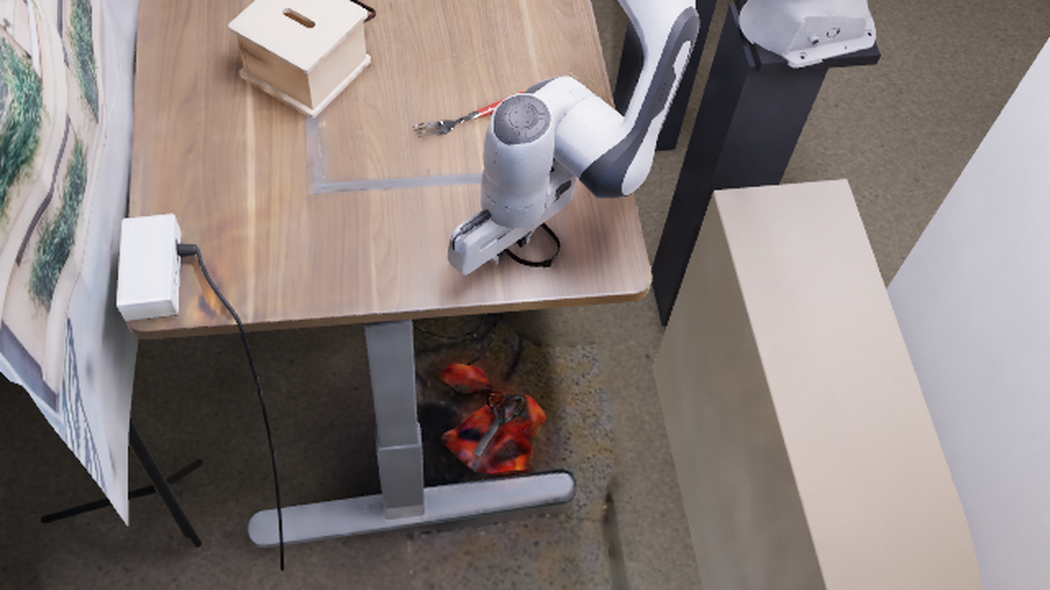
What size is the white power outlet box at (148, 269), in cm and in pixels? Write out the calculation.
Real size ≈ 14.6 cm
Opposite edges: (147, 317), (150, 216)
Size in pixels = √((150 − 147)² + (317 − 216)²) = 101 px
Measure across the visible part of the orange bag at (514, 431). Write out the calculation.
Real size ≈ 20.3 cm
Opposite edges: (467, 465), (544, 411)
Size in pixels = √((544 − 467)² + (465 − 411)²) = 94 px
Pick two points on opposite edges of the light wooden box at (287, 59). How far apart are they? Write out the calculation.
Real size ≈ 19.5 cm
Opposite edges: (242, 59), (370, 59)
Size in pixels = 370 − 242 = 128 px
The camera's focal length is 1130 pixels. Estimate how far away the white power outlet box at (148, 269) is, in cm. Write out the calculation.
Depth = focal length × real size / size in pixels = 1130 × 14.6 / 101 = 163.3 cm
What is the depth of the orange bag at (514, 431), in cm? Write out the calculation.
Depth = focal length × real size / size in pixels = 1130 × 20.3 / 94 = 244.0 cm
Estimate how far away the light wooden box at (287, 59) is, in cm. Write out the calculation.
Depth = focal length × real size / size in pixels = 1130 × 19.5 / 128 = 172.1 cm
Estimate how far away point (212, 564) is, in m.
2.236
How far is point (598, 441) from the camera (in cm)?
242.2
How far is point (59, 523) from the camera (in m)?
2.259
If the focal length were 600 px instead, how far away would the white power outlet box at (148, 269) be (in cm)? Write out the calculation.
Depth = focal length × real size / size in pixels = 600 × 14.6 / 101 = 86.7 cm
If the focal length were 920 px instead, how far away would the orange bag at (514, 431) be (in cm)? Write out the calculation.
Depth = focal length × real size / size in pixels = 920 × 20.3 / 94 = 198.7 cm
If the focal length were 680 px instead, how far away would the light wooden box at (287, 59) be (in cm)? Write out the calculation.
Depth = focal length × real size / size in pixels = 680 × 19.5 / 128 = 103.6 cm
